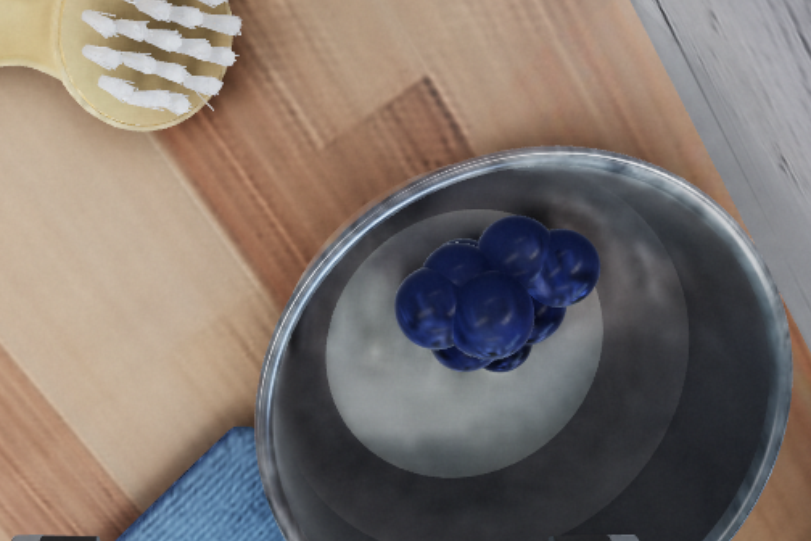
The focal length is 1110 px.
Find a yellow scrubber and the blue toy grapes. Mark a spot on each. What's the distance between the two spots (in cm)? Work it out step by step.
Yellow scrubber: pixel (132, 28), depth ≈ 21.8 cm
Blue toy grapes: pixel (528, 285), depth ≈ 24.9 cm
Gap in the image plane ≈ 9.8 cm
Depth gap = 24.9 − 21.8 = 3.1 cm
Total distance = √(gap in the image plane² + depth gap²) = √(9.8² + 3.1²) = 10.3 cm
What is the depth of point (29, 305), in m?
0.264
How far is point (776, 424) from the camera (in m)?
0.243
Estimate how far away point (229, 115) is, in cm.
25.5
